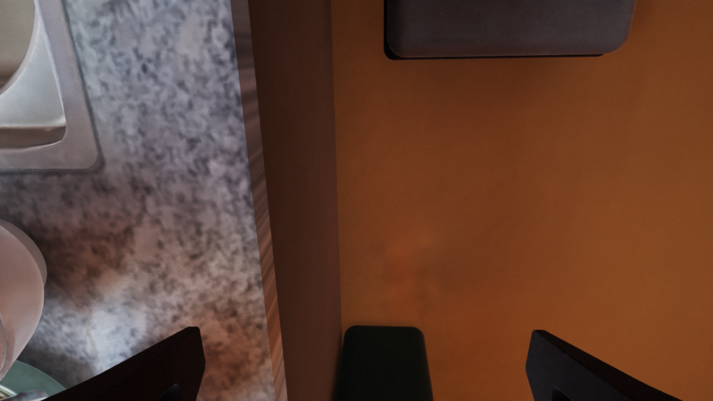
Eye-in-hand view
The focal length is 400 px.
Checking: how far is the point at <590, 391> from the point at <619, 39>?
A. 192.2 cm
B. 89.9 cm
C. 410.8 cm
B. 89.9 cm
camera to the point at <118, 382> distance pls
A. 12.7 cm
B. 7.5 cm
B. 7.5 cm
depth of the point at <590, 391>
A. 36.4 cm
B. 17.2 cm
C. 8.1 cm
C. 8.1 cm
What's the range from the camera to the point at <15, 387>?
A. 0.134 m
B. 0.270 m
B. 0.270 m
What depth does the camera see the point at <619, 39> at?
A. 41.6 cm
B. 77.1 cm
B. 77.1 cm
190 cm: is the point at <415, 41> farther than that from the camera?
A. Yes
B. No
B. No
